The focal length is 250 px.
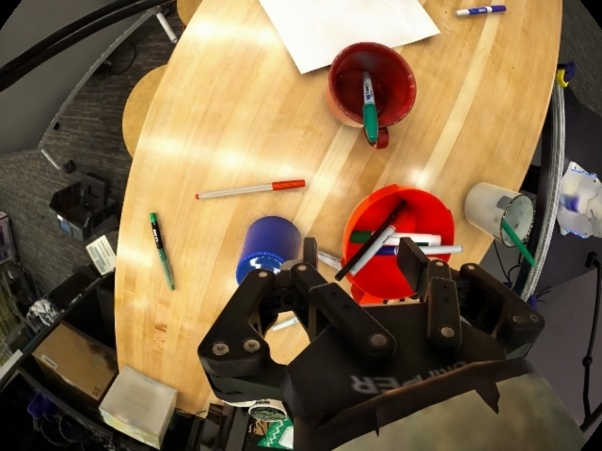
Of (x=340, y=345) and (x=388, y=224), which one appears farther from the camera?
(x=388, y=224)

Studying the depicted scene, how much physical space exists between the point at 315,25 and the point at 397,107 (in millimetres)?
155

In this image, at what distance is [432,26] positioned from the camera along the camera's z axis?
0.221 meters

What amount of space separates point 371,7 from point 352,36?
0.060 metres

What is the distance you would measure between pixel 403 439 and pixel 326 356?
45 mm

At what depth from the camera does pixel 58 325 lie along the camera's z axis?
0.752m

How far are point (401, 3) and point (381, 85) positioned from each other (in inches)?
5.65

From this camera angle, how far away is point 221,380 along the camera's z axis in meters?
0.067

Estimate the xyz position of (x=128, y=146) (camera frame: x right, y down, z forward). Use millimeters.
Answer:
(-520, -240, 593)

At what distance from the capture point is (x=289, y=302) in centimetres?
11.6

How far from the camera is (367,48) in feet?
0.632

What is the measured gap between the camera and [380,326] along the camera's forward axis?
7.3 cm

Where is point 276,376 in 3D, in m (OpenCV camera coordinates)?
(-0.008, 0.048, 0.068)

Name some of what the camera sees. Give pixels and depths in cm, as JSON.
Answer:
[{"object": "green pen", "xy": [155, 222], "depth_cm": 32.3}, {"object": "black pen", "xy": [380, 231], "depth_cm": 28.1}, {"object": "box", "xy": [137, 406], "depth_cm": 37.8}]

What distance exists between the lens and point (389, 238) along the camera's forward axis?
0.296 meters

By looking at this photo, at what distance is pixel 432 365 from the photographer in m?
0.061

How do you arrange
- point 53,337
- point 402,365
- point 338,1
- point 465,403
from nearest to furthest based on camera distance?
point 465,403, point 402,365, point 338,1, point 53,337

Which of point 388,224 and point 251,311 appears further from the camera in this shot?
point 388,224
